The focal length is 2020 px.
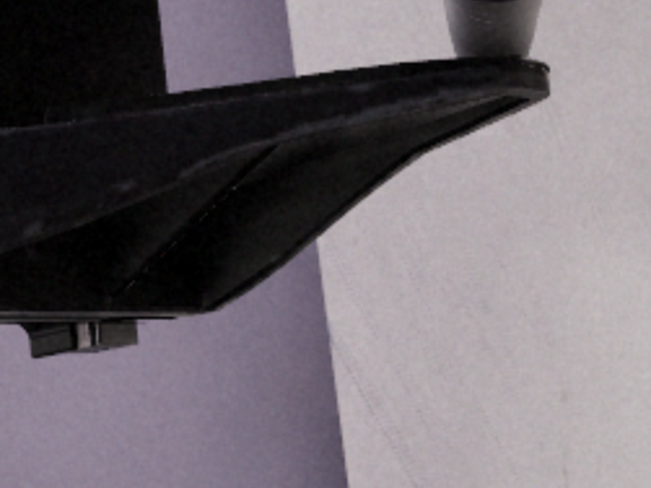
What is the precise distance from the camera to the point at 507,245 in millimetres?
566

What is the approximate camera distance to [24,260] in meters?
0.315

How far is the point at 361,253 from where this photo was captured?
0.729 meters

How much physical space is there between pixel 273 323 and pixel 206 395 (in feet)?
0.134

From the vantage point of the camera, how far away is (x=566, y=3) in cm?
49.1

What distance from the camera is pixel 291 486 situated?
2.822ft

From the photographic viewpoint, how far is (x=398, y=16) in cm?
63.4

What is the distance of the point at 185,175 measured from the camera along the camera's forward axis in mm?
291

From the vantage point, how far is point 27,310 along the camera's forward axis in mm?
315

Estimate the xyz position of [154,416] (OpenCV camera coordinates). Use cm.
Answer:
(-7.0, 7.1, 84.0)

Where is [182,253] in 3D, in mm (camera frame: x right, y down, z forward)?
(-24, 1, 341)

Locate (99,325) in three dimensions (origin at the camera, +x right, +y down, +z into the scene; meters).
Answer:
(-0.037, 0.014, 0.342)

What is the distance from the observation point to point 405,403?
27.68 inches
